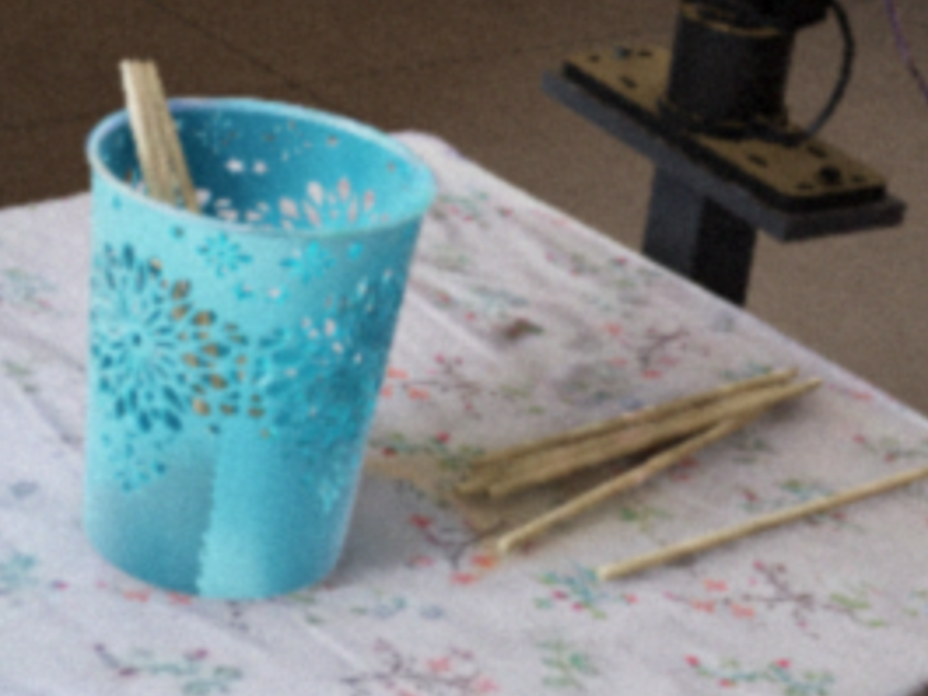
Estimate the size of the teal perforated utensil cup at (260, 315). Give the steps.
Physical span ≈ 19.1 cm
Endpoints: (257, 597), (263, 102)
Span in pixels = √((263 − 257)² + (597 − 102)²) = 495 px
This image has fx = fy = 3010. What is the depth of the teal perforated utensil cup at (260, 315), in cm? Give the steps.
Distance = focal length × physical span / span in pixels = 3010 × 19.1 / 495 = 116.1 cm
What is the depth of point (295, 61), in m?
2.914
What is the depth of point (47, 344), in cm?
130.0
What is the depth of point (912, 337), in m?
2.467
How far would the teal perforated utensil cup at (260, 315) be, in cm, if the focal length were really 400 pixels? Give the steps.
Distance = focal length × physical span / span in pixels = 400 × 19.1 / 495 = 15.4 cm
